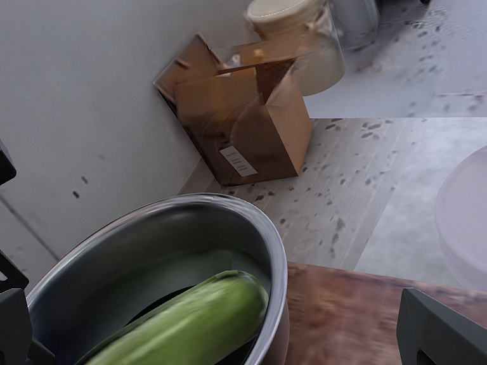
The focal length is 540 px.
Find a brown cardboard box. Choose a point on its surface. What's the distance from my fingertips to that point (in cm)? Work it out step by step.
Where the fingertips would meet: pixel (214, 310), depth: about 12.9 cm
Brown cardboard box: pixel (222, 97), depth: about 170.4 cm
Ahead = object depth - fingertip depth = 170.4 - 12.9 = 157.5 cm
Right of the fingertips: about -6.0 cm
Down from the fingertips: about -29.7 cm
Distance = sqrt(ahead^2 + right^2 + down^2) = sqrt(157.5^2 + (-6.0)^2 + (-29.7)^2) = 160.4 cm
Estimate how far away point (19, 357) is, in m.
0.123
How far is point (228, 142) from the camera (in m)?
1.809
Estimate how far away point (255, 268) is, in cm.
49.4
